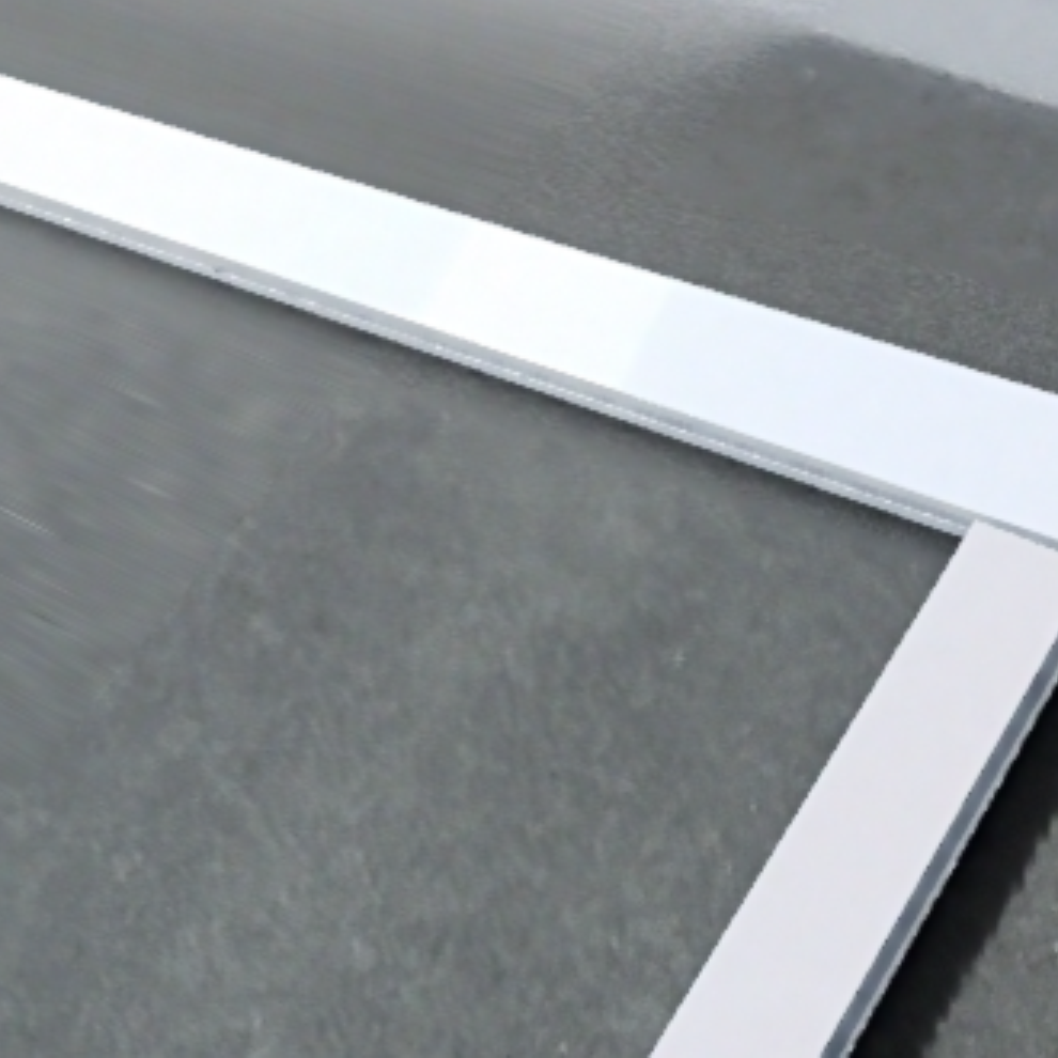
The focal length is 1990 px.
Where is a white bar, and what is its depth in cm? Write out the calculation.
Pixel: (998, 620)
Opposite edges: (821, 779), (958, 862)
Size in the image = √((958 - 821)² + (862 - 779)²) = 160 px
Real size ≈ 7.8 cm
Depth = focal length · real size / size in the image = 1990 · 7.8 / 160 = 97.0 cm
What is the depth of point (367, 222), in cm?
130.3
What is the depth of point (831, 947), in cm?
93.5
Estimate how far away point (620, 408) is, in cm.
119.1
